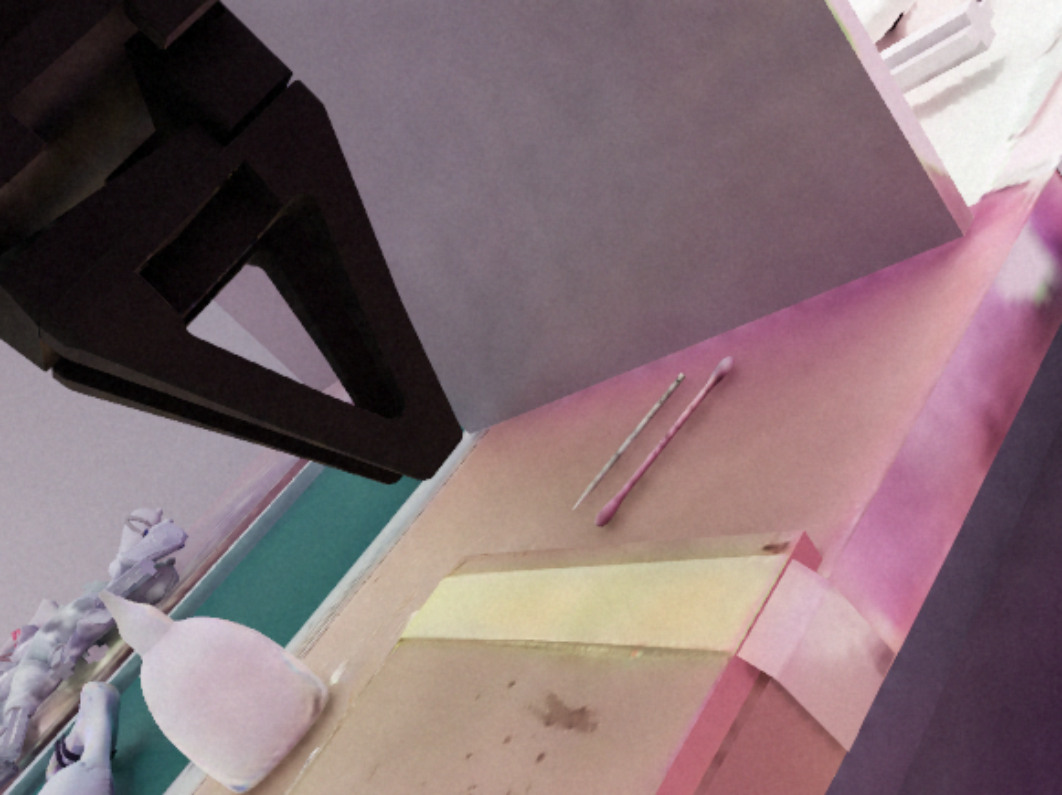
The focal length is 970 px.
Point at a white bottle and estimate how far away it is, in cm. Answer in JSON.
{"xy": [225, 724], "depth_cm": 33.9}
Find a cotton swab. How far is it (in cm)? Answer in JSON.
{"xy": [607, 510], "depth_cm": 29.3}
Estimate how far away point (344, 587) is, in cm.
47.0
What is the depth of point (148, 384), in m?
0.188
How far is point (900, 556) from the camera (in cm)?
20.7
